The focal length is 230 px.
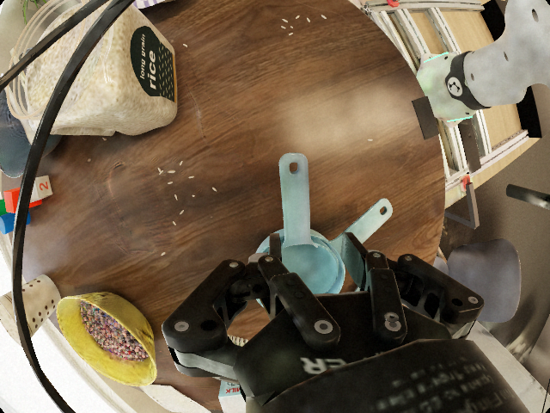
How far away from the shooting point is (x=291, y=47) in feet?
0.693

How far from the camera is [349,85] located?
0.223 m

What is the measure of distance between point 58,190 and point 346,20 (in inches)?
17.30

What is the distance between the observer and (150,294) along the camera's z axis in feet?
0.893

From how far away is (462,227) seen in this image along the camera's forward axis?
1465 mm

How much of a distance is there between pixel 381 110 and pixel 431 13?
1.672ft

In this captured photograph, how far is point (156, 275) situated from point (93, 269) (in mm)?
114

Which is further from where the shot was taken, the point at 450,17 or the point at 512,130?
the point at 512,130

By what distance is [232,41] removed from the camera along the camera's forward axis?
0.679ft

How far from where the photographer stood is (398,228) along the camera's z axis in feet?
0.861

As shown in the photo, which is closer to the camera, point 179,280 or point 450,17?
point 179,280

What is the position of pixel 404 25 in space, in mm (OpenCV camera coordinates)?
(306, -428, 378)

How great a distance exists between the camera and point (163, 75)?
0.573 feet

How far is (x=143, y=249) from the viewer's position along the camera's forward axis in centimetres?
25.7

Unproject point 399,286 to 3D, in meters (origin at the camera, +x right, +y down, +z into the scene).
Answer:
(0.071, 0.046, 0.116)

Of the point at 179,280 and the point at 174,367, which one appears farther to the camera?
the point at 174,367

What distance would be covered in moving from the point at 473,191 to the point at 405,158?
39.2 centimetres
